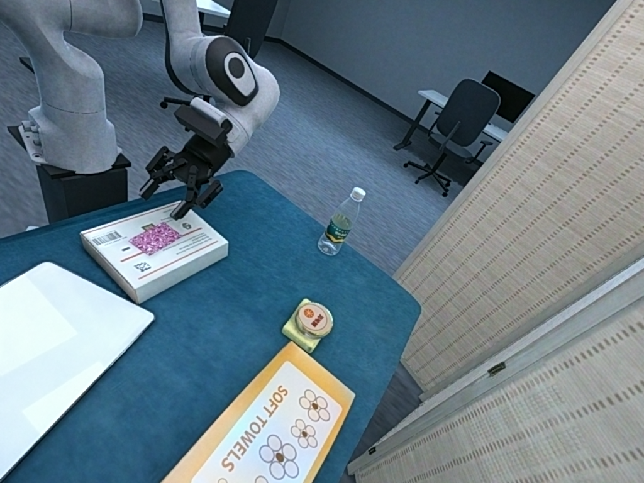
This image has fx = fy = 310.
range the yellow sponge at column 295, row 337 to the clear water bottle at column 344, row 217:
31.4 cm
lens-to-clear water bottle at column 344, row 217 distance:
75.6 cm
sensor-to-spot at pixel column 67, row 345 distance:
45.5 cm
